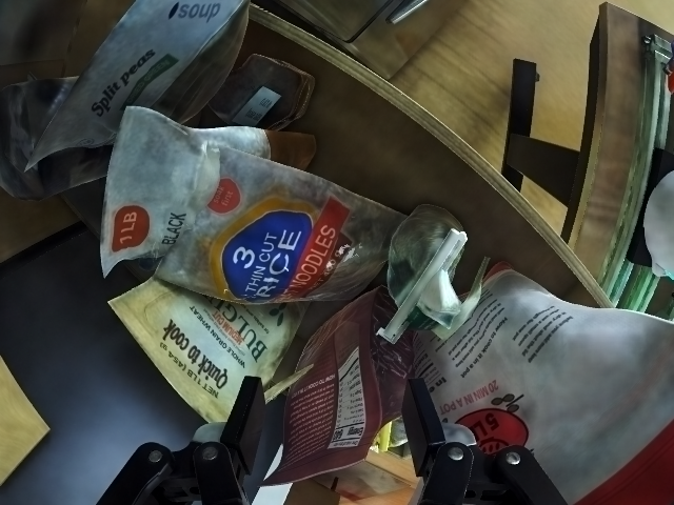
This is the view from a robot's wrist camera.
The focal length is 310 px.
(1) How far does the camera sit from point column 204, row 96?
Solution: 182 millimeters
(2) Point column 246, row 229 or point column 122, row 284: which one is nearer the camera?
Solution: point column 246, row 229
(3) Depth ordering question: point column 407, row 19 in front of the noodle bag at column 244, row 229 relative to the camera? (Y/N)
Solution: N
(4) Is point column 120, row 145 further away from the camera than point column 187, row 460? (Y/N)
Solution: Y
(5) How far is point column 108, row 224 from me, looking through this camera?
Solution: 174 millimeters
